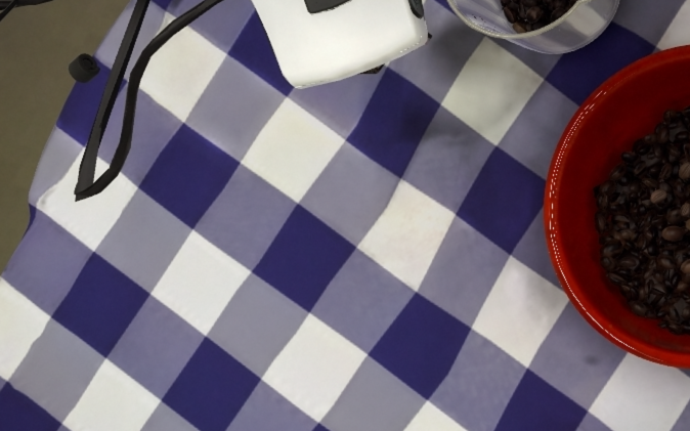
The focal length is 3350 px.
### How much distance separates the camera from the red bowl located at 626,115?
1.71 metres

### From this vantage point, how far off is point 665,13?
1.75 metres

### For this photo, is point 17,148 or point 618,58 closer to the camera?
Point 618,58

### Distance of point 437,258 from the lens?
1.77 metres

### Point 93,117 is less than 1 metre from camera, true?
No

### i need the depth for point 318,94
1.81 metres

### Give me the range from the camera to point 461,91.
1.78 metres

